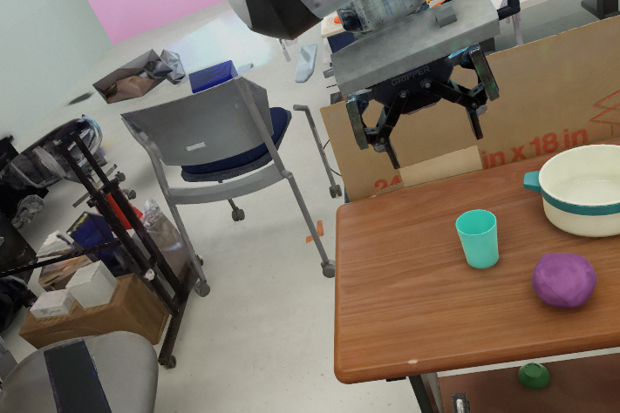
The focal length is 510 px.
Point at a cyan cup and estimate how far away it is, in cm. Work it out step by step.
Pixel: (477, 247)
Edges: (475, 210), (478, 268)
Size in the image = √((478 - 475)² + (268 - 210)²) = 58 px
True size ≈ 7.5 cm
Depth = focal length × true size / size in the image = 510 × 7.5 / 58 = 65.9 cm
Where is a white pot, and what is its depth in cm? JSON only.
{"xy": [600, 175], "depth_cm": 69.5}
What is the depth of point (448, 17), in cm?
39.6
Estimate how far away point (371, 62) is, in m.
0.42
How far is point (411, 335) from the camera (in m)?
0.62
